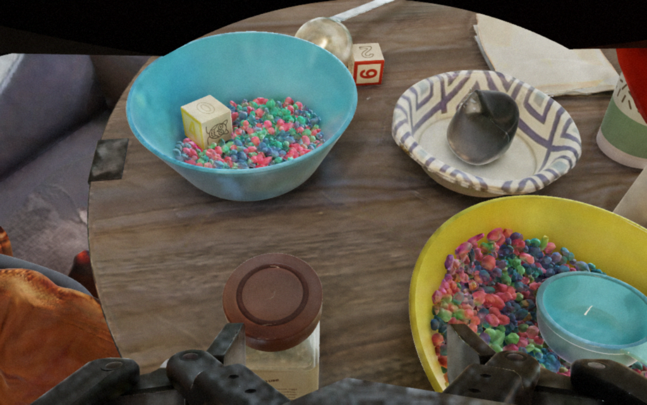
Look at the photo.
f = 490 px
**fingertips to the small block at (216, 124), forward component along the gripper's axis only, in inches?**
Around 8.7 in

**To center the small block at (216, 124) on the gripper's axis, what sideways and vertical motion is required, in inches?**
Left by 3.8 in, up by 4.3 in

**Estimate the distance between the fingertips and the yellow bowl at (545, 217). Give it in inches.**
Around 7.5 in

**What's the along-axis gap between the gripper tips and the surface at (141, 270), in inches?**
Around 6.4 in

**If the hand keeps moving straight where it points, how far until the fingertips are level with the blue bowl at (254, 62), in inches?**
Around 10.4 in

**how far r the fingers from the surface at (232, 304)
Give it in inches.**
Around 2.2 in

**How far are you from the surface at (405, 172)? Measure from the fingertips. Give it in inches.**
Around 9.9 in

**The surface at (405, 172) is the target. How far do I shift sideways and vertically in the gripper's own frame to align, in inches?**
Right by 2.4 in, up by 2.8 in

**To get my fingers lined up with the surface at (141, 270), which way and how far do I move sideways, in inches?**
Left by 5.4 in

